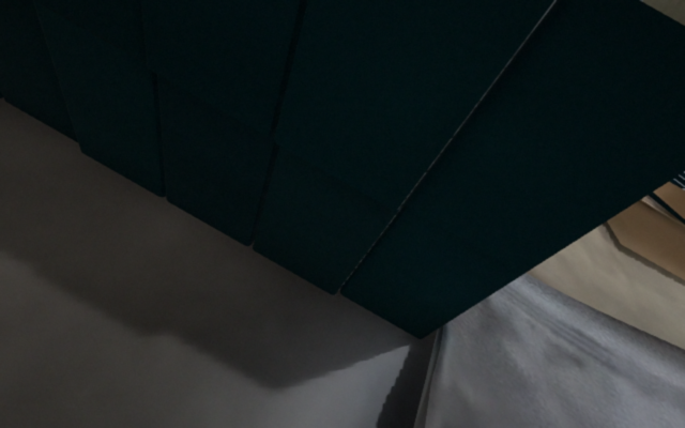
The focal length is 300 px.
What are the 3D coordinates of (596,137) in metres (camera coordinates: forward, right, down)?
(0.068, 0.058, -0.017)

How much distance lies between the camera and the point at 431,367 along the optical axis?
12.4cm

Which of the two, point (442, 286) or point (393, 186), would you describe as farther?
point (442, 286)

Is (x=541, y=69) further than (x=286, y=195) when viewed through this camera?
No

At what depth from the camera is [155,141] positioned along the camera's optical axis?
0.397ft

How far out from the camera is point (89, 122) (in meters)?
0.128

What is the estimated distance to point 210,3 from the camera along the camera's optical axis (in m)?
0.077

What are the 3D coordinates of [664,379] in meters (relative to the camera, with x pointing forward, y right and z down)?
(0.161, 0.172, 0.088)

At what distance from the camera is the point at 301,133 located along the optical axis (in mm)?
90

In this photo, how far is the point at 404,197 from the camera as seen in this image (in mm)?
91

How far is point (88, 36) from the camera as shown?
0.100 meters

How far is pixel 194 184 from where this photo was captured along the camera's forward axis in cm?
12.8

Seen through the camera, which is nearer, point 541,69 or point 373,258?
point 541,69

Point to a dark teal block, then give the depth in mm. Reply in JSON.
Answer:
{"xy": [118, 89], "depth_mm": 110}

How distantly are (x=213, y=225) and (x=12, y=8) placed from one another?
10.4 centimetres

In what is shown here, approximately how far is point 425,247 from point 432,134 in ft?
0.151

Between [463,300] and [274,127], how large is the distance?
0.095 m

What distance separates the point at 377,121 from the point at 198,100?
6.2cm
